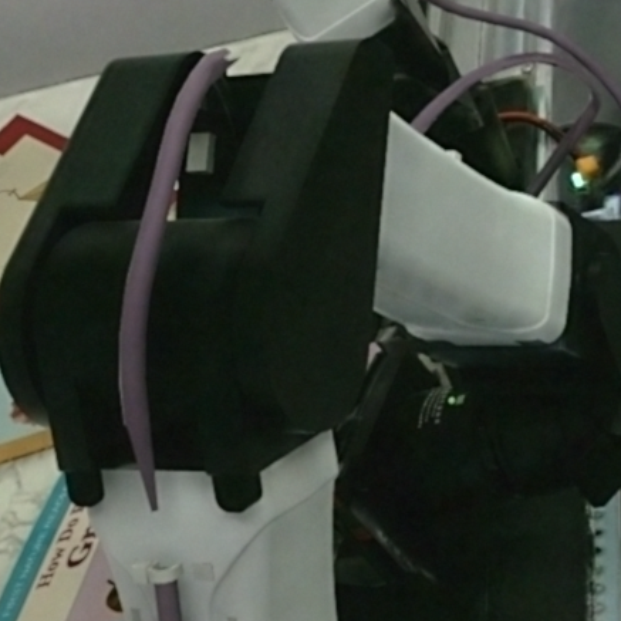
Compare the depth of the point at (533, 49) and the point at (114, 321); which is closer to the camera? point at (114, 321)
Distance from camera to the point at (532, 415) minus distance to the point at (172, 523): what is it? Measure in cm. 25.6
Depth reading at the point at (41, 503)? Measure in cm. 107.4
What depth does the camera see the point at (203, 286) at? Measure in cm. 53.1
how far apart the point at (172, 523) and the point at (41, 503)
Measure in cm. 53.1
